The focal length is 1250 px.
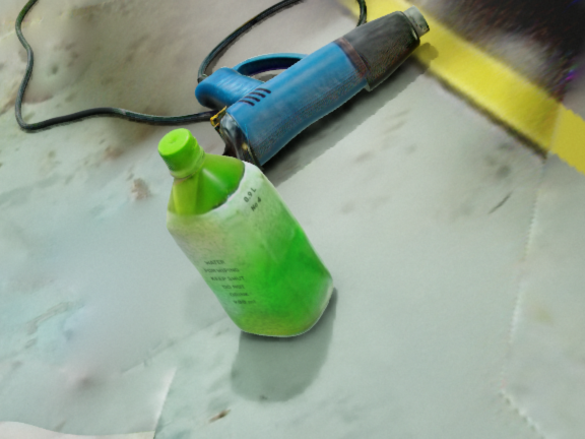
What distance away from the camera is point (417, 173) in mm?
1185

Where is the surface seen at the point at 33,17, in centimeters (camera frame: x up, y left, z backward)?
(29.3, 37.7, -181.5)

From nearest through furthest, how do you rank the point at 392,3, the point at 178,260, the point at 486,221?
the point at 486,221, the point at 178,260, the point at 392,3

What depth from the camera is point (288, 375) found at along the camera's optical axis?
3.537ft

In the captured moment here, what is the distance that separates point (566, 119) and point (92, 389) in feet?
1.66

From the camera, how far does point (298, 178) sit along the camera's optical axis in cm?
126.4

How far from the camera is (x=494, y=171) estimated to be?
113.9 cm

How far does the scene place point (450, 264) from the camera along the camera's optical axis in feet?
3.55

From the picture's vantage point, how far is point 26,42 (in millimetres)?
1752

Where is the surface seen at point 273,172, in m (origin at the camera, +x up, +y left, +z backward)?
(0.049, 0.019, -1.290)

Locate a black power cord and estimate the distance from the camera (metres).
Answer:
[192, 118], 1.420 metres

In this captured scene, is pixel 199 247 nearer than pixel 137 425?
Yes

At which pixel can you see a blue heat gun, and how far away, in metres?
(262,122), 1.253 metres

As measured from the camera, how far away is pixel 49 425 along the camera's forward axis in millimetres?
1176

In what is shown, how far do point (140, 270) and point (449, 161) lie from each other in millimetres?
335

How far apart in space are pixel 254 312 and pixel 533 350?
250 millimetres

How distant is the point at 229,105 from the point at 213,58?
0.15 m

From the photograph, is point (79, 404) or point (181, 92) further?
point (181, 92)

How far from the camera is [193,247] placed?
1.05m

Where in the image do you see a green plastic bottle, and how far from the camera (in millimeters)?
(262, 295), 1069 millimeters
